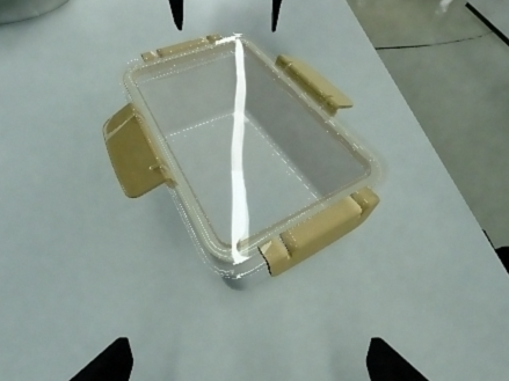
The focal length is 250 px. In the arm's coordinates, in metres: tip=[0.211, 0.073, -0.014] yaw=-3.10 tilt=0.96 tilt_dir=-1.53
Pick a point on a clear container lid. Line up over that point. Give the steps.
Clear container lid: pixel (256, 132)
Where the gripper would land: (249, 349)
Error right in the image: about 0.004 m
Error up in the image: about 0.106 m
Image right, in the arm's axes = (cos(yaw), sin(yaw)) = (cos(-3.10), sin(-3.10)) = (-0.999, -0.042)
Image up, in the arm's axes = (-sin(yaw), cos(yaw)) = (0.042, -0.999)
Move = error right * image right + error up * image up = 0.004 * (-0.999, -0.042) + 0.106 * (0.042, -0.999) = (0.000, -0.106) m
Target = tip + move = (0.211, 0.073) + (0.000, -0.106) = (0.211, -0.033) m
Length of the move = sqrt(0.000^2 + (-0.106)^2) = 0.106 m
Lined up before the move (within 0.02 m)? 0.106 >= 0.02, so no
